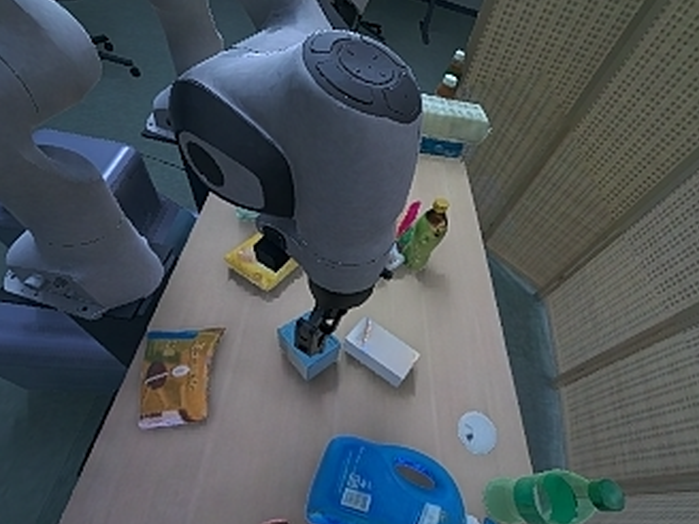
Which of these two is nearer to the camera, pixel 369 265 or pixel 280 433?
pixel 369 265

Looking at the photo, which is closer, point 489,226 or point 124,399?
point 124,399

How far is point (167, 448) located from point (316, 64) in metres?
0.531

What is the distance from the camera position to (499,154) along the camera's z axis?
1.506 metres

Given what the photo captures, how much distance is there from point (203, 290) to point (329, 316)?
382 millimetres

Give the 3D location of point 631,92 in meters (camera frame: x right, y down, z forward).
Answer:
(1.043, -0.600, 1.147)

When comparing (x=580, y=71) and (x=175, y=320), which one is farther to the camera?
(x=580, y=71)

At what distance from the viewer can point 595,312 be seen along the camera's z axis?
50.30 inches

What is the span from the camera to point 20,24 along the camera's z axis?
0.388 meters

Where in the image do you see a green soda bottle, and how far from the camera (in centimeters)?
[557,501], 32.0 centimeters

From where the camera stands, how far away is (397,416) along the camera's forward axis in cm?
52.9

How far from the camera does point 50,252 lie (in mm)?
526

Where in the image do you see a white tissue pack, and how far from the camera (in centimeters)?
(437, 118), 101.6 centimeters

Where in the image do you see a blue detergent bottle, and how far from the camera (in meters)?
(382, 503), 0.379 meters

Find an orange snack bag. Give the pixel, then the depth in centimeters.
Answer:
(173,399), 49.7 centimeters

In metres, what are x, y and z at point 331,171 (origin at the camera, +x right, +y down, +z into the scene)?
(-0.007, -0.050, 0.204)

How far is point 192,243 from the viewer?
28.45 inches

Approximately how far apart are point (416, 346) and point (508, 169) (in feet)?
4.201

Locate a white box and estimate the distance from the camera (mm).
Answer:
[382, 352], 560 mm

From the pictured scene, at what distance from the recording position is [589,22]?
112.4cm

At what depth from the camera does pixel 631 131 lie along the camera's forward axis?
3.828ft

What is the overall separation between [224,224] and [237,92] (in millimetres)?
586
